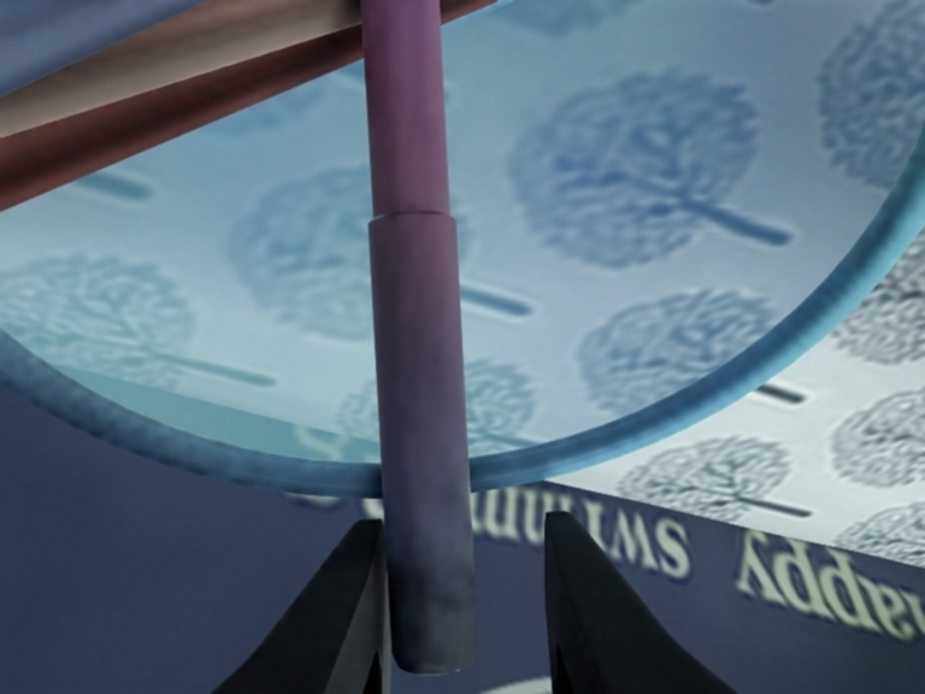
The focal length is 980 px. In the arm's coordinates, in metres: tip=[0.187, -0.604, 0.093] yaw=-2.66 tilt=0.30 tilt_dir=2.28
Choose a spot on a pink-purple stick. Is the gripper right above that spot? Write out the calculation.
Pink-purple stick: at (417, 147)
Going straight down, the gripper lands at: (416, 85)
Error right in the picture ≈ -0.002 m
Error up in the picture ≈ 0.040 m, after correcting for the viewing angle (in raw pixels, the point is below the landing spot)
Picture right, in the arm's axes = (cos(yaw), sin(yaw)) = (cos(-2.66), sin(-2.66)) = (-0.886, -0.463)
Picture up, in the arm's axes = (-sin(yaw), cos(yaw)) = (0.463, -0.886)
Move = error right * picture right + error up * picture up = -0.002 * (-0.886, -0.463) + 0.040 * (0.463, -0.886) = (0.020, -0.035) m
New position = tip + move = (0.187, -0.604) + (0.020, -0.035) = (0.207, -0.639) m
Distance to move = sqrt(0.020^2 + (-0.035)^2) = 0.040 m
Lined up (within 0.02 m)? 0.040 >= 0.02, so no
